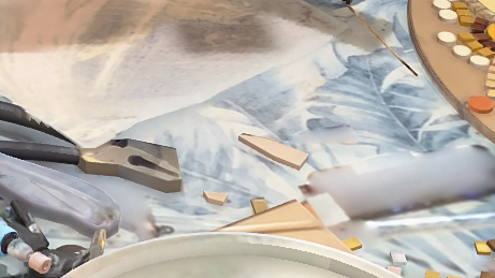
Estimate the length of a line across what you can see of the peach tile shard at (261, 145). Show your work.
Actual span ≈ 5.1 cm
Edges: (238, 136), (304, 162)
Apparent span = √((304 − 238)² + (162 − 136)²) = 71 px
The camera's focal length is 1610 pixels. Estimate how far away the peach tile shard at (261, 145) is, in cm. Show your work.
Distance from the camera = focal length × actual span ÷ apparent span = 1610 × 5.1 ÷ 71 = 115.6 cm
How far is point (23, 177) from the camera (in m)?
1.00
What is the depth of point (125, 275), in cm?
74.5
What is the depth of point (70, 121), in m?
1.06
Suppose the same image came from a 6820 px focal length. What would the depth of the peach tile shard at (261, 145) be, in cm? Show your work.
Distance from the camera = focal length × actual span ÷ apparent span = 6820 × 5.1 ÷ 71 = 489.9 cm
